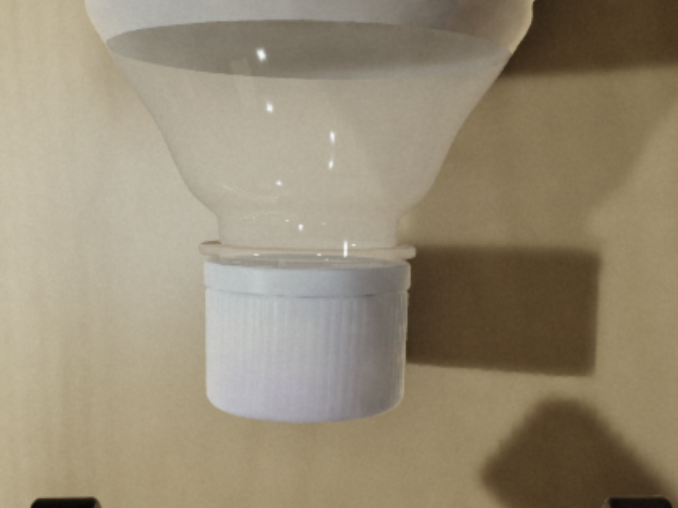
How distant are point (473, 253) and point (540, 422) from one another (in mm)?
32

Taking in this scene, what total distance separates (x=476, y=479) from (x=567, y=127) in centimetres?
6.4

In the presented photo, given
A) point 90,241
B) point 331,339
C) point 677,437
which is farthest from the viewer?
point 90,241

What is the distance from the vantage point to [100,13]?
12.4 cm

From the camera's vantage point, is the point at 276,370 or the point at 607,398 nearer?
the point at 276,370

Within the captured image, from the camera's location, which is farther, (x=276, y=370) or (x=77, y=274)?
(x=77, y=274)

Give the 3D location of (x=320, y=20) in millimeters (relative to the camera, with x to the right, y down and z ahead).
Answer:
(-2, -27, 110)

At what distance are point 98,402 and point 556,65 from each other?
0.11 m

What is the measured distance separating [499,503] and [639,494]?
0.02 metres

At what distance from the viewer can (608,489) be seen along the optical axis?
0.529 ft

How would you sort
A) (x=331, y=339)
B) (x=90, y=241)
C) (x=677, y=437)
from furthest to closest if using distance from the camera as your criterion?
(x=90, y=241)
(x=677, y=437)
(x=331, y=339)

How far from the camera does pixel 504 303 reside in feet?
0.54

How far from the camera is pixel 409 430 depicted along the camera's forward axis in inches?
6.84

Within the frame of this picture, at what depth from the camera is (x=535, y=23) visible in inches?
6.34

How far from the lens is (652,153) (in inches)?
6.12

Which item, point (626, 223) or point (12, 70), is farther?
point (12, 70)

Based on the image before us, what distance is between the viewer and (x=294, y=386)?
128 mm

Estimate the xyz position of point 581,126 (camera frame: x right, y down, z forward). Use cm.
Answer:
(4.1, -2.2, 15.9)

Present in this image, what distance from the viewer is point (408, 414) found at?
17.4cm

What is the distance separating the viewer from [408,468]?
6.86 inches

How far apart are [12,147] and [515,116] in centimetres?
10.8

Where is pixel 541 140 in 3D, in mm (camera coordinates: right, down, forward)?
(35, -19, 162)

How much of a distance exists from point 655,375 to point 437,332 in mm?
38
